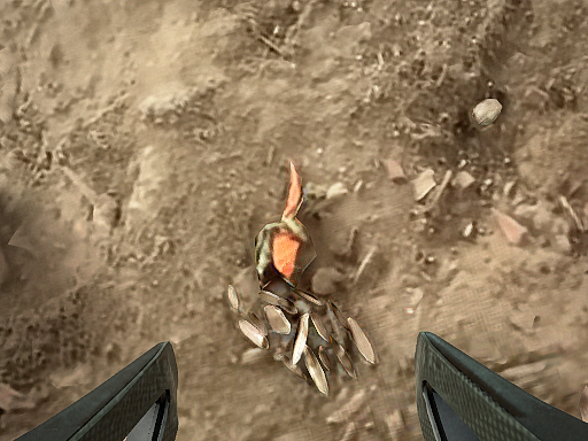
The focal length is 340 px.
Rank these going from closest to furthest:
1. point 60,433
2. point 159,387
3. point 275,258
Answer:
point 60,433
point 159,387
point 275,258

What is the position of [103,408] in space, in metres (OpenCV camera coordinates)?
(-0.034, 0.034, 0.061)

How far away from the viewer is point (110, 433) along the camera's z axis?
0.061 metres

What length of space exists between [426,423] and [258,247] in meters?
0.106

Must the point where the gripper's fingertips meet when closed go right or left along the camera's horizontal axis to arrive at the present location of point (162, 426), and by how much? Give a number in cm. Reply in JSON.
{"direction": "left", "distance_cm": 3.2}

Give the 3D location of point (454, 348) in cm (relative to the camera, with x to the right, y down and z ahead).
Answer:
(3.9, 3.1, 8.2)

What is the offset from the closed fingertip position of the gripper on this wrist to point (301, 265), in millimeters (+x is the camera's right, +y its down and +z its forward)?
(4, -15, 76)

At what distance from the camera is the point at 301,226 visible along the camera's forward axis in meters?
0.169

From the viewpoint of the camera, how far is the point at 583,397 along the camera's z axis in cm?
17.2

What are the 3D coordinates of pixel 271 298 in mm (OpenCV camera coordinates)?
(-11, 39, 172)

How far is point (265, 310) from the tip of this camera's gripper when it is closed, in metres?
0.080

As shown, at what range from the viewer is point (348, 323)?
6.83 inches

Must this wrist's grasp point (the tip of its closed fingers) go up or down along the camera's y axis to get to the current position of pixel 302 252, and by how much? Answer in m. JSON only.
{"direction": "up", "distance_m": 0.022}

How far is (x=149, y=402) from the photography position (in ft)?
0.248

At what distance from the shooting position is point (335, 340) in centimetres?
17.4

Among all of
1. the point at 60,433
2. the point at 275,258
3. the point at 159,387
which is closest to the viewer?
the point at 60,433

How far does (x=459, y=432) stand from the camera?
7.9 cm

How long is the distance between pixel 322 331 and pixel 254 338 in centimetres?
3.4

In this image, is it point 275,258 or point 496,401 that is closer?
point 496,401

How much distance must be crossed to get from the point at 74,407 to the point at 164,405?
1.21 inches

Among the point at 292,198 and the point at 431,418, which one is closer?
the point at 431,418

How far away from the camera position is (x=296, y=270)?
17.0 centimetres

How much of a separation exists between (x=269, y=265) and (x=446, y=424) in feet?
0.341

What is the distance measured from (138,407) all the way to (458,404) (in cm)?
6.7

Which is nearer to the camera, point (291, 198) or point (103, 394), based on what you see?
point (103, 394)

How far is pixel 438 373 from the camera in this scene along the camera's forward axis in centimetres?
7.8

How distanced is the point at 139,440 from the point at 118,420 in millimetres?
21
